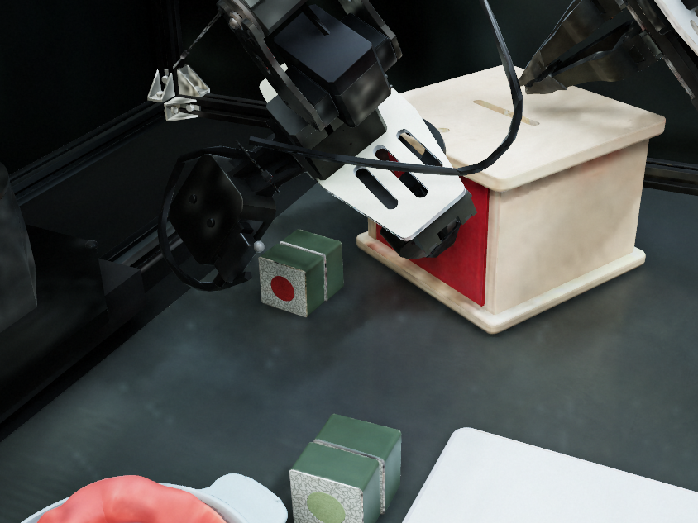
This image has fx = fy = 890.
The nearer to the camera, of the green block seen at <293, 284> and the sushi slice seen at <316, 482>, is the sushi slice.
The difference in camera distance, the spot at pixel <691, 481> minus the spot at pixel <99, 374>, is -9 cm.
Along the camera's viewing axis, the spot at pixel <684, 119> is 72 cm out.
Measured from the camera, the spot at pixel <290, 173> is 46 cm away.
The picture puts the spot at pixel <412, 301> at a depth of 59 cm.
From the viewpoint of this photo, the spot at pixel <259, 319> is 58 cm away.
